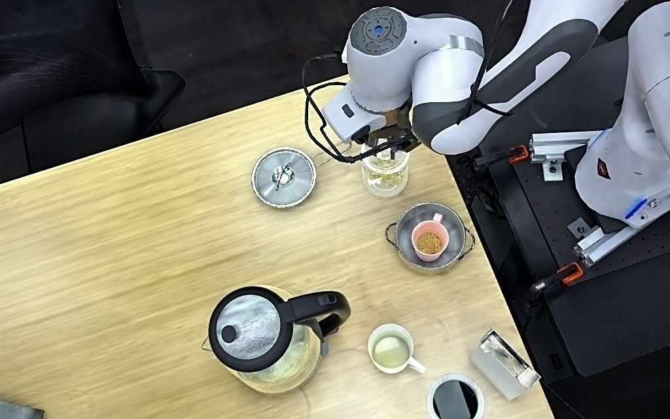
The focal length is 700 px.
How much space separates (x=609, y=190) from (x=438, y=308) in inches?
13.95

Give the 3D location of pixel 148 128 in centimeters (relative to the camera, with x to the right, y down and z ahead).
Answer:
(-44.6, -19.3, 166.5)

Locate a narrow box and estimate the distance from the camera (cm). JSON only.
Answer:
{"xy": [488, 355], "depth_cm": 103.2}

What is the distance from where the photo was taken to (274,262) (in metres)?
1.26

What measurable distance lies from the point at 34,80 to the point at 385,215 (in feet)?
3.05

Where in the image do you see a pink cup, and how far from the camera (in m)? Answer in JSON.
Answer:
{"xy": [432, 226], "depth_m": 1.202}

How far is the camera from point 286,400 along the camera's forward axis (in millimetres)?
1170

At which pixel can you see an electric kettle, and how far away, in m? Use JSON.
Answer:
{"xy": [282, 338], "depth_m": 0.974}

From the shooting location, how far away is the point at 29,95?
1.66m

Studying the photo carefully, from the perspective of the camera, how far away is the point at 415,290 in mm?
1219

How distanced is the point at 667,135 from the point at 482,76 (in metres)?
0.32

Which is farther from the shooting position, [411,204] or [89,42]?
[89,42]

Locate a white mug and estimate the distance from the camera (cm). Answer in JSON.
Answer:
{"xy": [392, 338], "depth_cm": 118.6}

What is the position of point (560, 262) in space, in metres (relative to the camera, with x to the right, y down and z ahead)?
(0.414, 0.097, 1.278)

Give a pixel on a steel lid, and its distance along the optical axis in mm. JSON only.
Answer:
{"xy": [284, 170], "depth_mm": 1275}

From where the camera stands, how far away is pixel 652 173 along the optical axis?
43.20 inches

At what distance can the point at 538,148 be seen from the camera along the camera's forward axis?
1.31 metres

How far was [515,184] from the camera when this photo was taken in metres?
1.35

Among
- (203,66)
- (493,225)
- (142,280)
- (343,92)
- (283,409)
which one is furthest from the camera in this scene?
(203,66)

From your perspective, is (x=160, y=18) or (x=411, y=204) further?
(x=160, y=18)

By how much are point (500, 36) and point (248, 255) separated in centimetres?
135.8

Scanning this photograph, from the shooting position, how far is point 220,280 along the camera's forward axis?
1.25 meters
